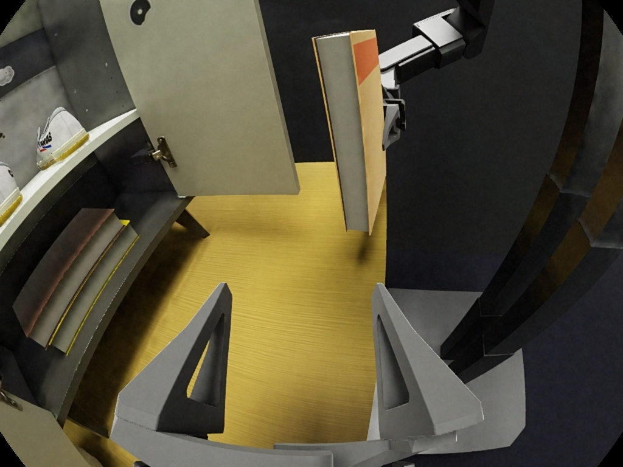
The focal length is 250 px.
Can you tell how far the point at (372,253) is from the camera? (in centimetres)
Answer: 45cm
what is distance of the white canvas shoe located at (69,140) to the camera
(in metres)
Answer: 0.23m
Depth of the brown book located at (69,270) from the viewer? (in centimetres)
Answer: 26cm
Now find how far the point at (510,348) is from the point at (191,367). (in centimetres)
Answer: 55cm
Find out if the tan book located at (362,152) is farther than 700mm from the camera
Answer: no
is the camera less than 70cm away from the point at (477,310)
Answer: yes
